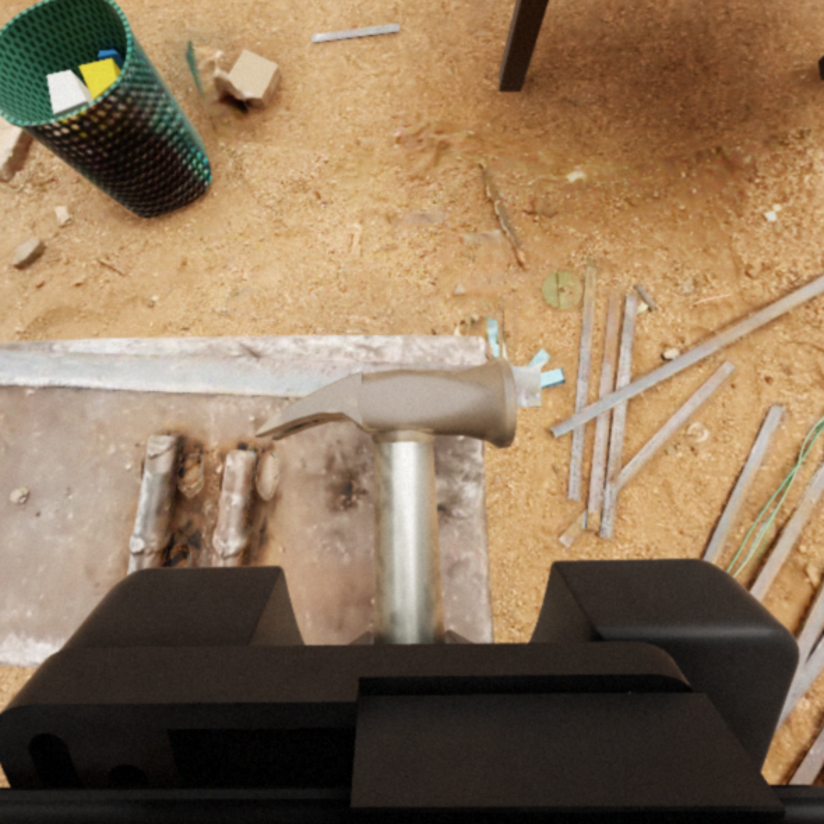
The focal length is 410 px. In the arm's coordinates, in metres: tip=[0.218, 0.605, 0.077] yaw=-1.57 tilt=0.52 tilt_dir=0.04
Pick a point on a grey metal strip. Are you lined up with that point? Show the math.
Grey metal strip: at (173, 379)
Spot straight below the gripper: (405, 605)
Gap right in the image ≈ -0.113 m
Gap up in the image ≈ 0.104 m
Image right, in the arm's axes = (cos(yaw), sin(yaw)) = (cos(-1.57), sin(-1.57)) = (0.001, -1.000)
Image up, in the arm's axes = (-sin(yaw), cos(yaw)) = (1.000, 0.001)
Move = gap right × image right + gap up × image up = -0.113 × (0.001, -1.000) + 0.104 × (1.000, 0.001) = (0.104, 0.113) m
New position = tip + move = (0.218, 0.605) + (0.104, 0.113) = (0.322, 0.718) m
Length of the move = √(0.104² + 0.113²) = 0.154 m
Lined up (within 0.02 m)? 0.154 ≥ 0.02, so no
